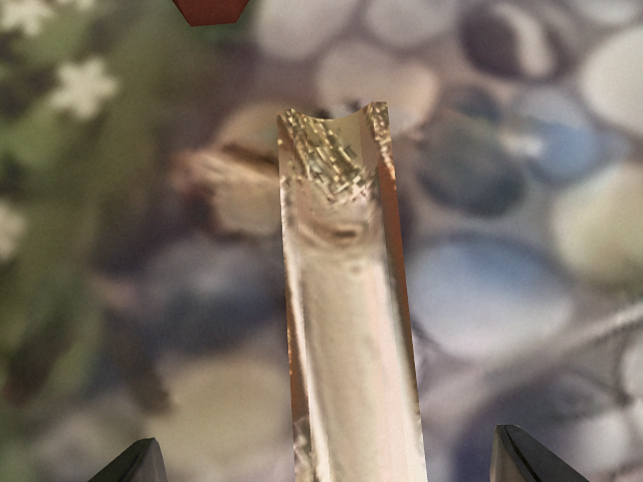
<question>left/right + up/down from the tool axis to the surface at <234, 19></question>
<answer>Left: 0.031 m; up: 0.057 m</answer>
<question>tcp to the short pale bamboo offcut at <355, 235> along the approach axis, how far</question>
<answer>0.099 m</answer>
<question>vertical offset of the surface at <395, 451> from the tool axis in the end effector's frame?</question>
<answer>Down: 0.049 m</answer>
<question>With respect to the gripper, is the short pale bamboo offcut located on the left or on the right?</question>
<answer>Right</answer>
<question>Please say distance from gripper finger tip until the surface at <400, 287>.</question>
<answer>0.085 m</answer>
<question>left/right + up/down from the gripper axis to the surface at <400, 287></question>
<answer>Right: 0.024 m; down: 0.012 m</answer>
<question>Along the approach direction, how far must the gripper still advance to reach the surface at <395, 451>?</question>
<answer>0.054 m</answer>
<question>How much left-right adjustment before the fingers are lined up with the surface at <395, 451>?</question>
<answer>Right: 0.021 m</answer>
